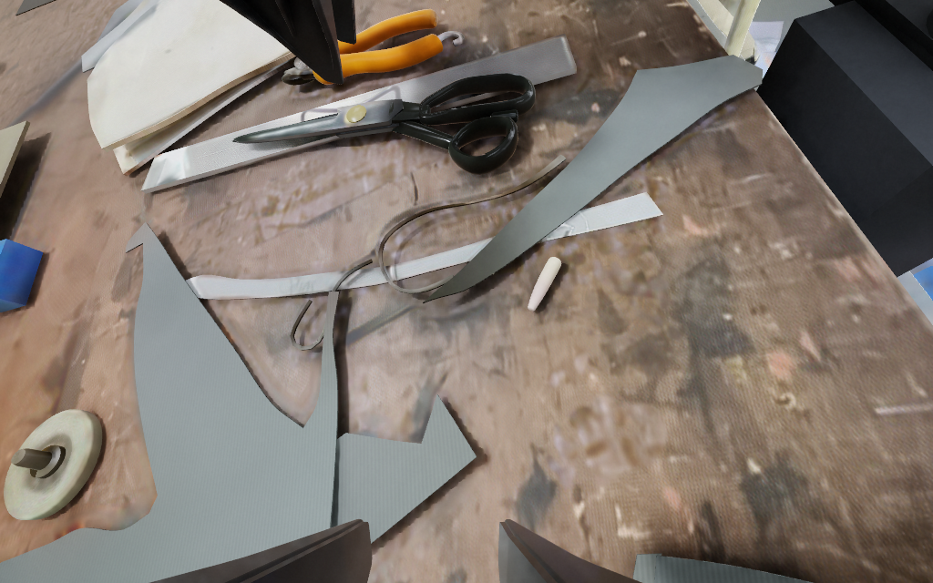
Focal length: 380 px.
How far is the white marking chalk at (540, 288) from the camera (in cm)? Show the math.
Actual size ≈ 3.5 cm
Opposite edges: (529, 309), (557, 257)
Apparent size = √((557 − 529)² + (309 − 257)²) = 59 px
Distance = focal length × actual size ÷ apparent size = 380 × 3.5 ÷ 59 = 22.5 cm
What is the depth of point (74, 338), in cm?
30.0
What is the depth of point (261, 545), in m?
0.197
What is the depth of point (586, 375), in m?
0.201
